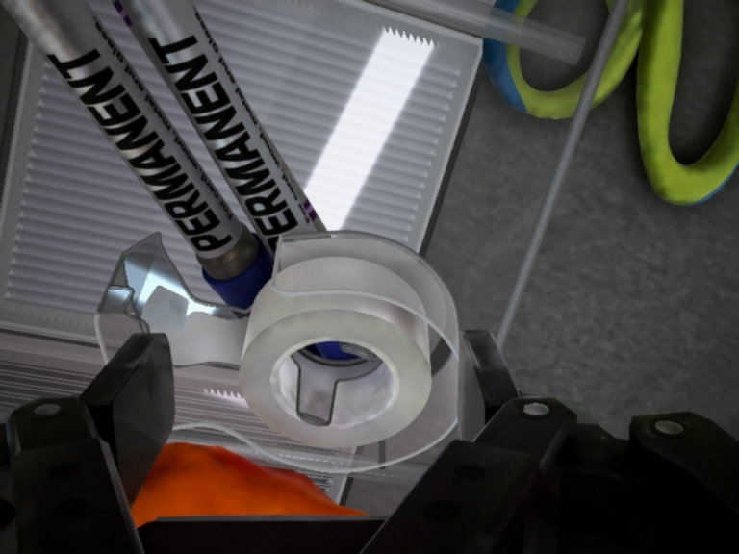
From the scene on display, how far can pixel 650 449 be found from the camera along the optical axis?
0.368ft

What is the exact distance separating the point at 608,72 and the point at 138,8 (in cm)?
13.0

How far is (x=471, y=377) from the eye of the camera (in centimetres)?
14.9

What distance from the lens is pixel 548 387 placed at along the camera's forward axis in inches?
10.54

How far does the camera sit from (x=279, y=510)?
183 mm

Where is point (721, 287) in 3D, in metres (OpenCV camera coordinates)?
(0.118, 0.003, 0.270)

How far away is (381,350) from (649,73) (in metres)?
0.116

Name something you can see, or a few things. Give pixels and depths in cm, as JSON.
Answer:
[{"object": "small clear tape dispenser", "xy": [410, 347], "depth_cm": 17.5}]

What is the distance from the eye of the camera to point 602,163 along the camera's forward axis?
24.4 cm

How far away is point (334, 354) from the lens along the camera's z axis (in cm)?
20.5

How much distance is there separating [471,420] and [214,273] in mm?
75

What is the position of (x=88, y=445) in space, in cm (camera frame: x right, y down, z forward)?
(-3.6, 2.1, 10.3)

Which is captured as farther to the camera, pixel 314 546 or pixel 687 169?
pixel 687 169

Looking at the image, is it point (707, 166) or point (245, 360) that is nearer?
point (245, 360)

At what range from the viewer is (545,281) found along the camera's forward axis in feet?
0.833

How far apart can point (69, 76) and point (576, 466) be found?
11.3 cm

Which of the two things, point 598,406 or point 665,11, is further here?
point 598,406

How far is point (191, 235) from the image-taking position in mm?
183
